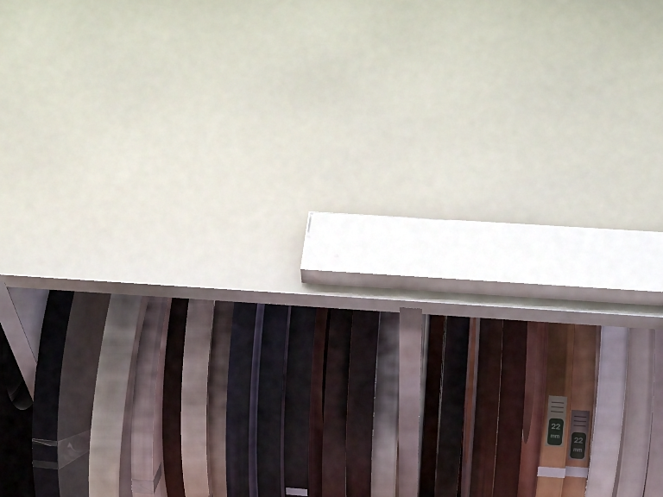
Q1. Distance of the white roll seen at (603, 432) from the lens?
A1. 1078 mm

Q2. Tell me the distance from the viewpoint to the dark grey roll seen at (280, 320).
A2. 1103 mm

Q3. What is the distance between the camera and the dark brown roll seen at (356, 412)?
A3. 1115 mm

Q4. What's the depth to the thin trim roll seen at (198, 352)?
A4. 1108 mm

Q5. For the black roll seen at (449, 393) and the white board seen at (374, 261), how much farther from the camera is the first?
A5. 182 mm

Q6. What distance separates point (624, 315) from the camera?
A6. 938 mm

